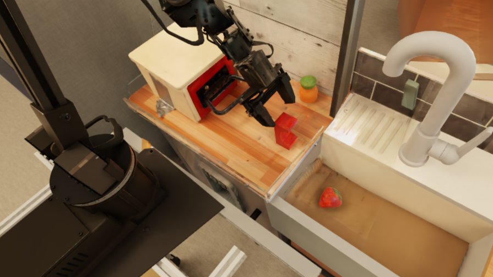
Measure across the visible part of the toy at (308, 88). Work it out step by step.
True size ≈ 5.4 cm
Opposite edges: (308, 74), (308, 102)
Size in pixels = 102 - 74 = 28 px
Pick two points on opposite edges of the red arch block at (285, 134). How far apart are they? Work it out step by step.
True size ≈ 6.8 cm
Opposite edges: (285, 112), (286, 149)
Size in pixels = √((286 - 285)² + (149 - 112)²) = 37 px
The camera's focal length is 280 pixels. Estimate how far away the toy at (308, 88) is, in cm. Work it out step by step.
Distance from the camera = focal length × true size / size in pixels = 280 × 5.4 / 28 = 54.0 cm
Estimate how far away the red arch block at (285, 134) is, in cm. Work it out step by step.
Distance from the camera = focal length × true size / size in pixels = 280 × 6.8 / 37 = 51.5 cm
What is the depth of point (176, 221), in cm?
39.3
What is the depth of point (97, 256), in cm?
35.4
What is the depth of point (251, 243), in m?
0.97
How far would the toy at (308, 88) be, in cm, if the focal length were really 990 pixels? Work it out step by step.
Distance from the camera = focal length × true size / size in pixels = 990 × 5.4 / 28 = 190.9 cm
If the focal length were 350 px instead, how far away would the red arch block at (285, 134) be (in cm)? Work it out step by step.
Distance from the camera = focal length × true size / size in pixels = 350 × 6.8 / 37 = 64.3 cm
